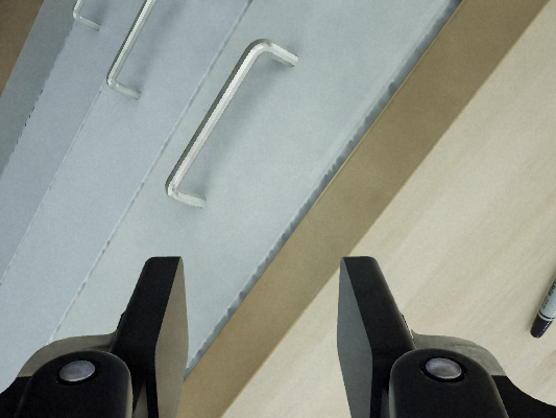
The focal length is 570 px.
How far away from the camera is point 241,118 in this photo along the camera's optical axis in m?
0.335

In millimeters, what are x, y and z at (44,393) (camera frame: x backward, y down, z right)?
(-63, 21, -27)

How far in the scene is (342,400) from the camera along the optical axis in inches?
13.06

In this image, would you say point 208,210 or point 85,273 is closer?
point 208,210

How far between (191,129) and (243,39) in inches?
2.65

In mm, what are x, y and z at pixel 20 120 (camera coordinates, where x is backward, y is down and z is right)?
(-656, -104, -303)

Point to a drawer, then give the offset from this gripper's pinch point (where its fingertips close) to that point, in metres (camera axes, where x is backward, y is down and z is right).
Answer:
[71,71], offset (-0.452, -0.158, -0.206)

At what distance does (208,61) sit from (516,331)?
0.905 feet

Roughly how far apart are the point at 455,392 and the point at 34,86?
0.673 metres

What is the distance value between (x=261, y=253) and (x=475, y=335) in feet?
0.519

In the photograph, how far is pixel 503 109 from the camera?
0.765 ft

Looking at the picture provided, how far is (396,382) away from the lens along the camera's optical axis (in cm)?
6.7

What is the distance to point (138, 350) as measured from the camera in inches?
3.06

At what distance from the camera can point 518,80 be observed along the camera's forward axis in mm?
227

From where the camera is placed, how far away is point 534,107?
0.242m

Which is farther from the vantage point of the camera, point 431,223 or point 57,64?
point 57,64

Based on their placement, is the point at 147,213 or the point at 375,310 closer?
the point at 375,310

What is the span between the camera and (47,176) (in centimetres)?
54.9
